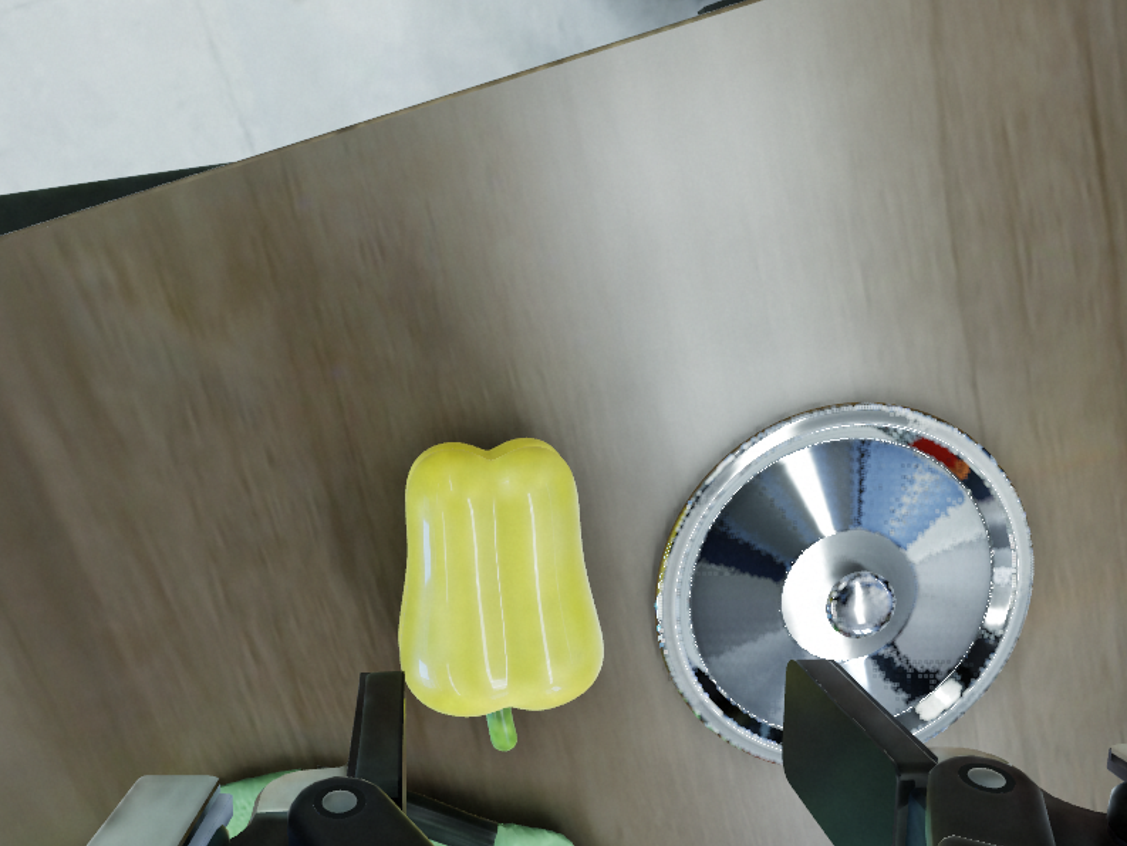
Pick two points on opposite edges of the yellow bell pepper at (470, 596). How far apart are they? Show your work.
Real size ≈ 4.0 cm
Endpoints: (402, 601), (589, 589)
Size in pixels = √((589 - 402)² + (601 - 589)²) = 187 px
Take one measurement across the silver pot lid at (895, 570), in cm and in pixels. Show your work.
Real size ≈ 9.7 cm
Endpoints: (655, 607), (1032, 550)
Size in pixels = √((1032 - 655)² + (607 - 550)²) = 381 px
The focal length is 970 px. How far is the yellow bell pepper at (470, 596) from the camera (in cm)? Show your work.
Depth = focal length · real size / size in pixels = 970 · 4.0 / 187 = 20.7 cm
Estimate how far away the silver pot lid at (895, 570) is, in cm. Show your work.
Depth = focal length · real size / size in pixels = 970 · 9.7 / 381 = 24.7 cm
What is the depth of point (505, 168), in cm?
22.1
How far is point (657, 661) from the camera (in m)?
0.251
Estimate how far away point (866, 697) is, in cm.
14.5
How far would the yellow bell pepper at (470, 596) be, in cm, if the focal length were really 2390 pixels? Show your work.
Depth = focal length · real size / size in pixels = 2390 · 4.0 / 187 = 51.1 cm
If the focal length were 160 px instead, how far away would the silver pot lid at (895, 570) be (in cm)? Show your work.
Depth = focal length · real size / size in pixels = 160 · 9.7 / 381 = 4.1 cm
